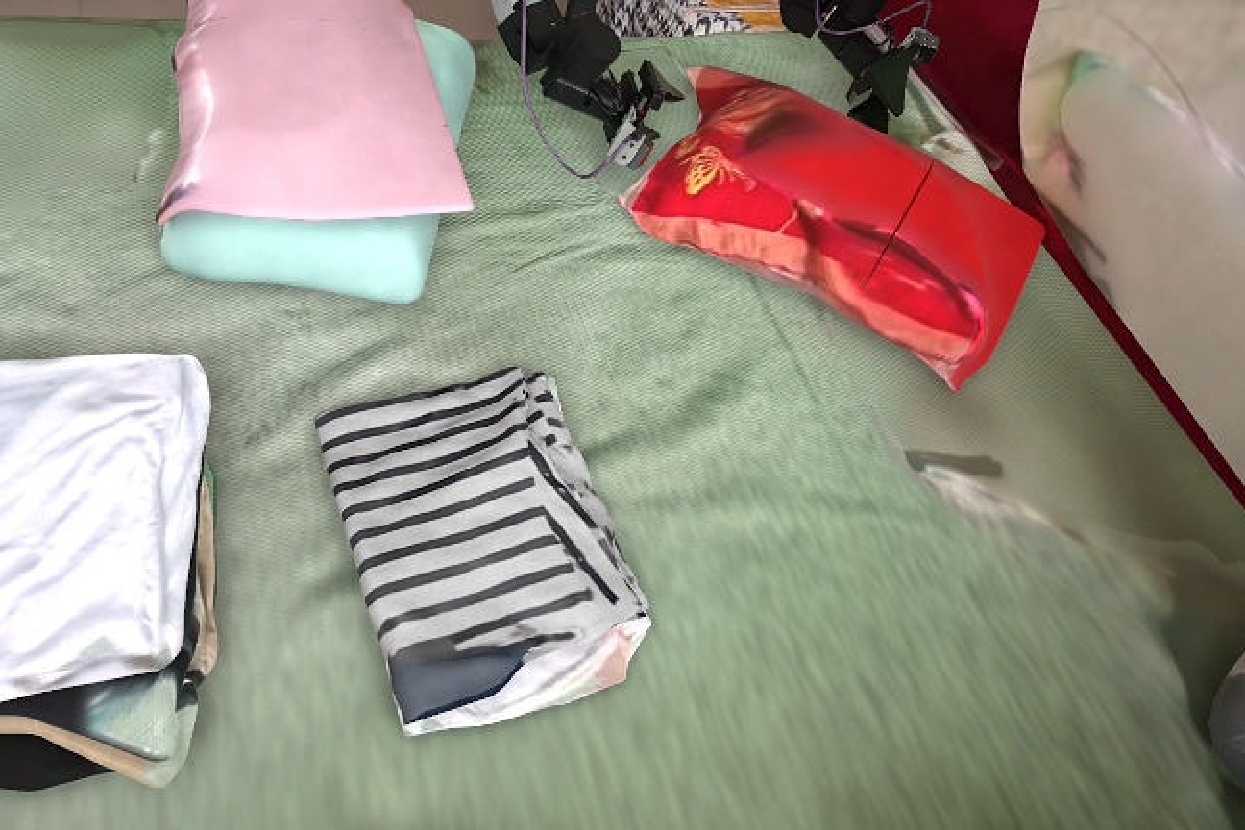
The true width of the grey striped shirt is 0.26 meters.
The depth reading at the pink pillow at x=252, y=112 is 0.99 meters.
